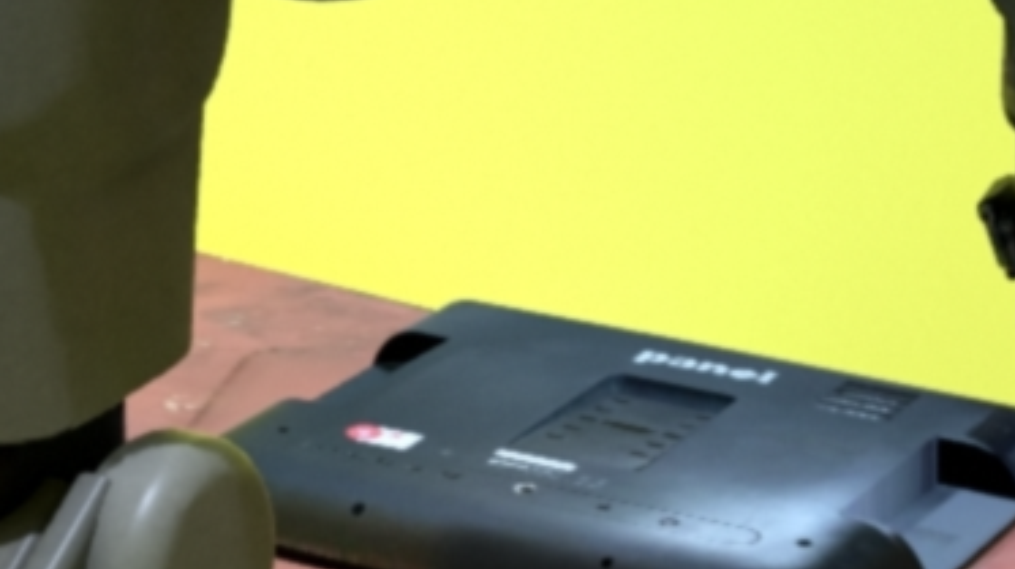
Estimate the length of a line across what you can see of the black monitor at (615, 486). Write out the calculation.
True span ~ 45.0 cm
Opposite edges: (253, 414), (979, 559)
Span in pixels = sqrt((979 - 253)**2 + (559 - 414)**2) = 740 px
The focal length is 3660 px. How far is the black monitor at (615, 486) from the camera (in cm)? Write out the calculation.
Depth = focal length * true span / span in pixels = 3660 * 45.0 / 740 = 222.6 cm
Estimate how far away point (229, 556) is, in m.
1.811
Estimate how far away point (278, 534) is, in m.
2.128
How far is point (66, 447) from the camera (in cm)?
180.1
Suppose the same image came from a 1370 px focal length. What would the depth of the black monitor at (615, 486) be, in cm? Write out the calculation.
Depth = focal length * true span / span in pixels = 1370 * 45.0 / 740 = 83.3 cm
